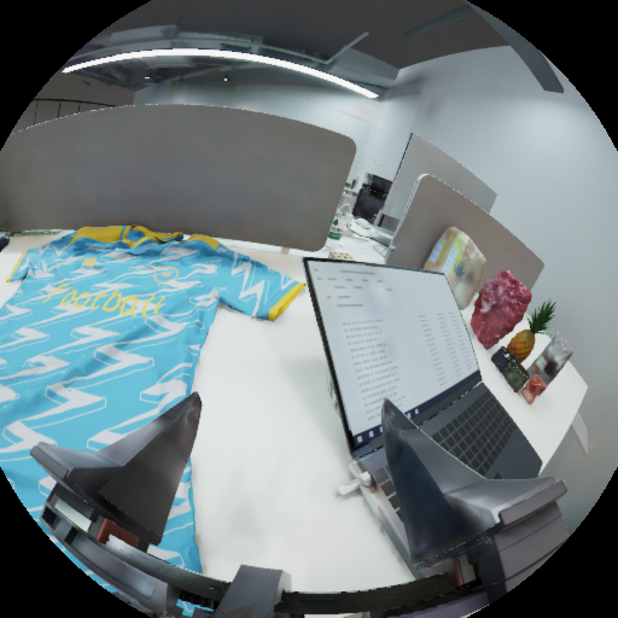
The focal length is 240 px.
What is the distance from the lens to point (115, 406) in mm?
190

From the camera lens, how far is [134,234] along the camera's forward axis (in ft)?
1.502

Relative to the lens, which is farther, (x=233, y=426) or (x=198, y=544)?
(x=233, y=426)

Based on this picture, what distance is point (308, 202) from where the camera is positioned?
55.0 cm

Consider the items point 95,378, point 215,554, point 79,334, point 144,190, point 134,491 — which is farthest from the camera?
point 144,190

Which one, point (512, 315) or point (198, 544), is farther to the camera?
point (512, 315)

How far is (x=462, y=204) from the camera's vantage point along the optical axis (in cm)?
61.2

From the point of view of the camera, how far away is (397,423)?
81 millimetres

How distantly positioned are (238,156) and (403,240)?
51.2cm

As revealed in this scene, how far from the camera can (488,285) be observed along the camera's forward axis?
21.07 inches

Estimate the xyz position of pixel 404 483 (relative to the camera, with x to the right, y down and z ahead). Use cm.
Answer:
(3.5, 6.4, 6.7)

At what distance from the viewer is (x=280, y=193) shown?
52.3cm

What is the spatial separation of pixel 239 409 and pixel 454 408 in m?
0.324

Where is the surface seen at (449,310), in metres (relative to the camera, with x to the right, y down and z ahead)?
(0.280, 0.004, 0.419)

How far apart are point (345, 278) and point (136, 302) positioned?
0.336 m

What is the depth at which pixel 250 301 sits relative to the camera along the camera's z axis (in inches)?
15.82

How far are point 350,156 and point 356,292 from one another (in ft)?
1.285
